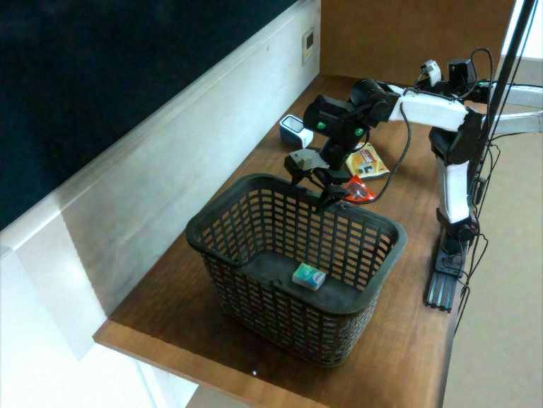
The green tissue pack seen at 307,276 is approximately 7.5 centimeters in width.
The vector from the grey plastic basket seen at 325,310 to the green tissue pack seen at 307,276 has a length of 35.5 centimeters.
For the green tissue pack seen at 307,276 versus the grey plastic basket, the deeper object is the green tissue pack.
